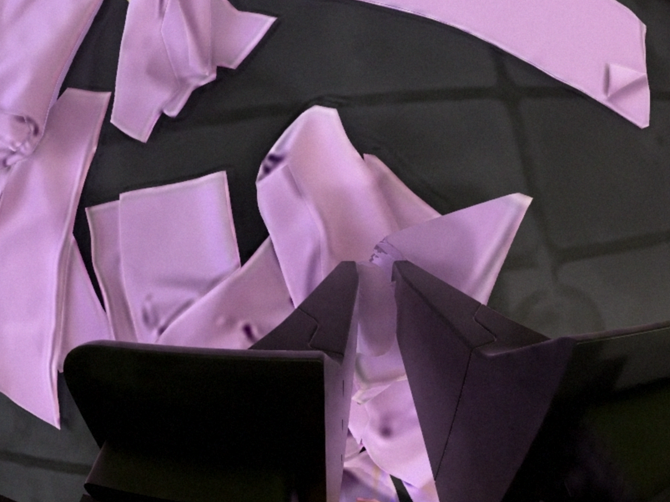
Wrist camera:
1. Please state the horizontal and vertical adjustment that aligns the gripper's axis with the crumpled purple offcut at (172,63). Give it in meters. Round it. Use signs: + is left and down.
[+0.09, -0.06]
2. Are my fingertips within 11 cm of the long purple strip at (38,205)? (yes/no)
no
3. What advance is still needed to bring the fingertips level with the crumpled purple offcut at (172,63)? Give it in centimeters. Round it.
11
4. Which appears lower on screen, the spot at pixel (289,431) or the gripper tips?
the spot at pixel (289,431)
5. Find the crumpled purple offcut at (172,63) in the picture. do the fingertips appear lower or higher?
lower
